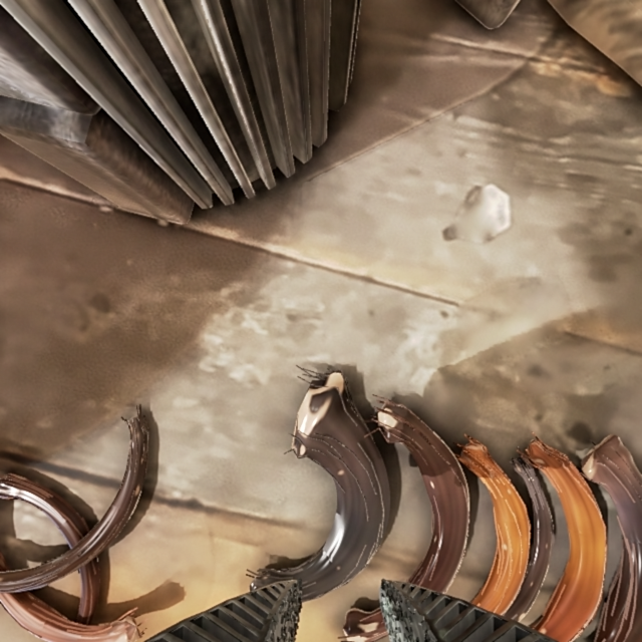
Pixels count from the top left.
Compute the depth of the spot at x=214, y=179 in camera coordinates.
(1) 22.8 cm
(2) 10.9 cm
Answer: (2)
Checking alignment with the spot at x=435, y=456: does the arm go left or right?
(1) right
(2) left
Answer: (1)
sideways move needed to align with the spot at x=214, y=179?
(1) left 4.3 cm
(2) right 4.3 cm
Answer: (1)
How far must the end effector travel sideways and vertically to aim directly at the spot at x=269, y=128?
(1) right 2.4 cm, then down 14.3 cm
(2) left 2.4 cm, then down 14.3 cm
(3) right 2.4 cm, then up 14.3 cm
(4) left 2.4 cm, then up 14.3 cm
Answer: (4)
Would a 2.4 cm advance of the TCP along its approach vector fall short of the spot at x=269, y=128?
(1) Yes
(2) No
Answer: (2)
Estimate how much forward motion is left before the fingertips come level with the spot at x=435, y=456.
(1) 3.3 cm
(2) 6.1 cm
(3) 1.8 cm
Answer: (1)
